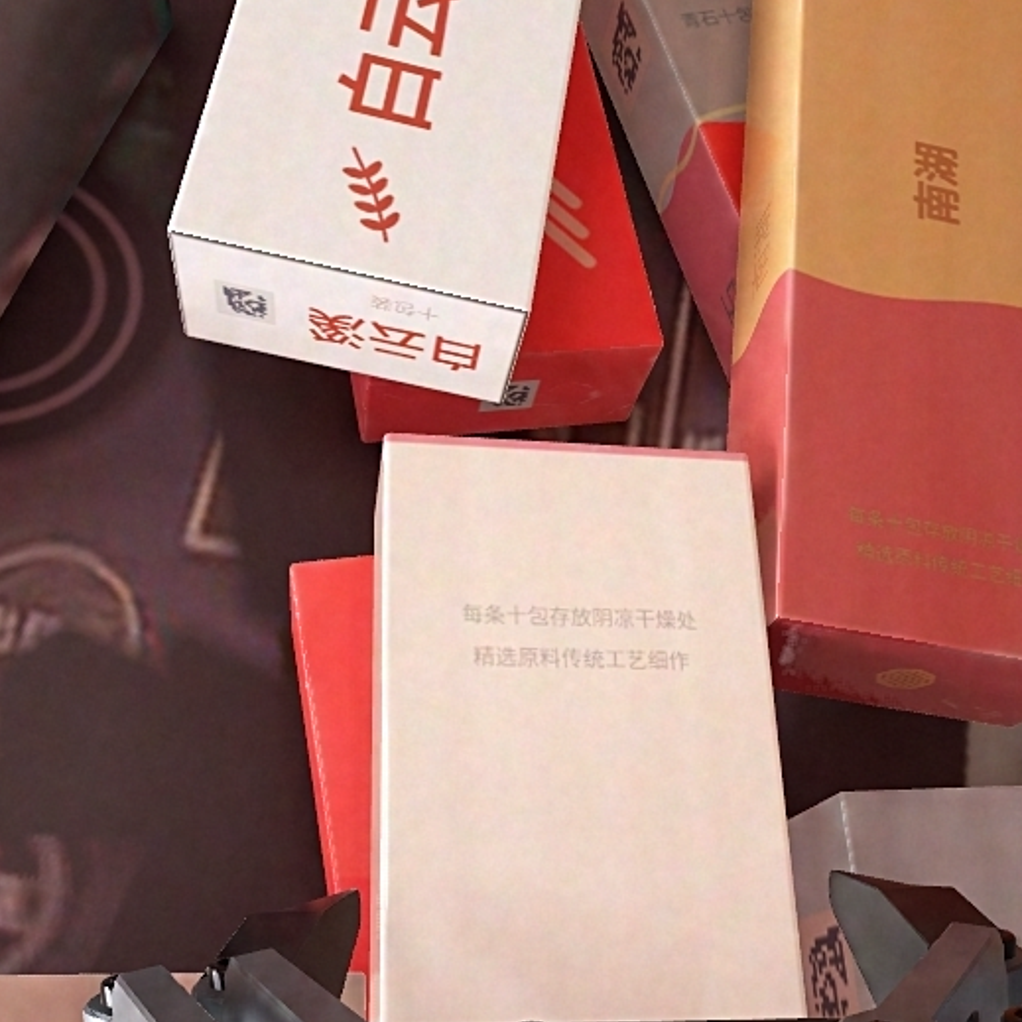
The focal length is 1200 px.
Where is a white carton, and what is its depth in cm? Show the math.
Position in the image: (383, 16)
Endpoints: (210, 89), (557, 146)
Size in the image = sqrt((557 - 210)^2 + (146 - 89)^2) = 352 px
Actual size: about 9.0 cm
Distance from the camera = focal length * actual size / size in the image = 1200 * 9.0 / 352 = 30.7 cm
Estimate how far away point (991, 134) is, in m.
0.35
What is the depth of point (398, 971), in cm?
24.1
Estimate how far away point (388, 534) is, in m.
0.27
